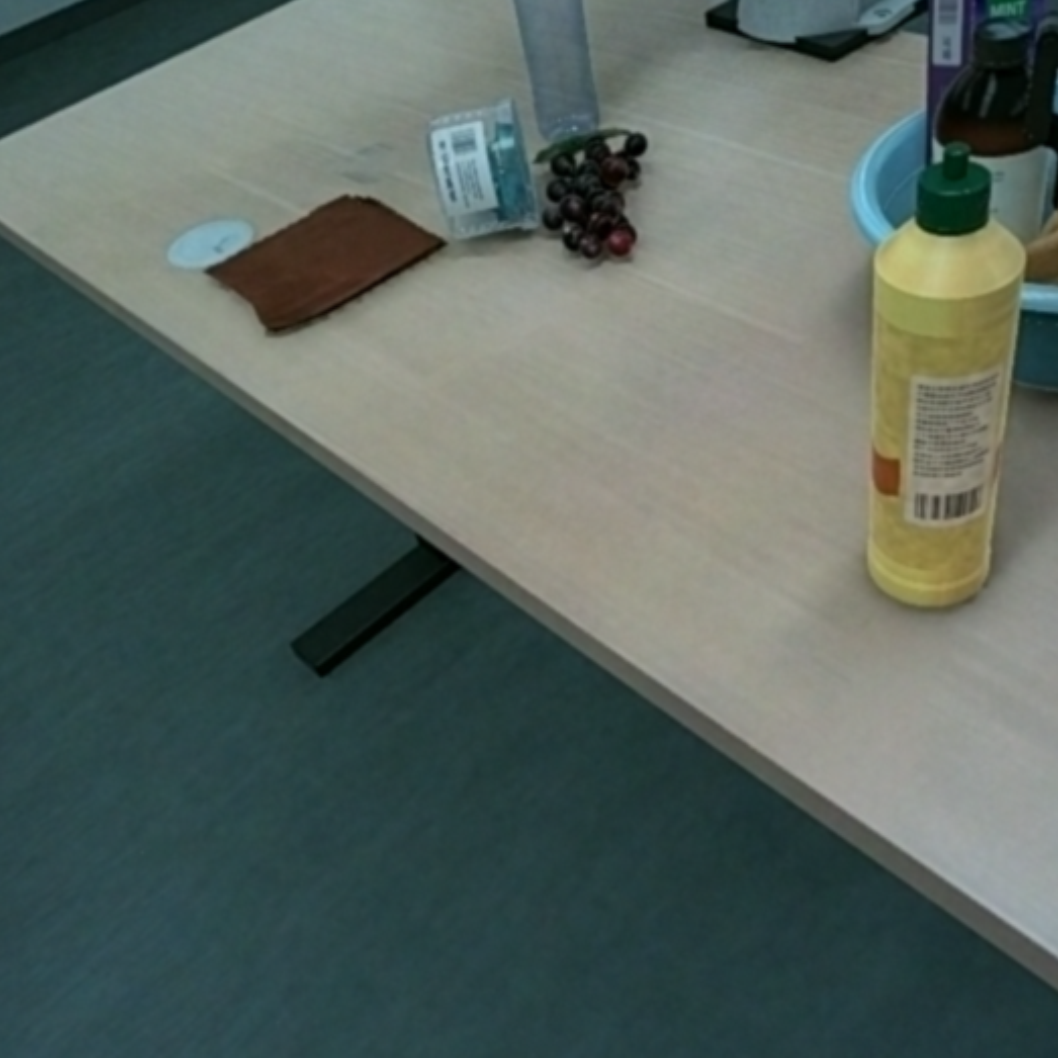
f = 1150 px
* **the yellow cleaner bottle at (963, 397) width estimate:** 2.2 inches.
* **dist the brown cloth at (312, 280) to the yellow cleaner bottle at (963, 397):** 22.9 inches.
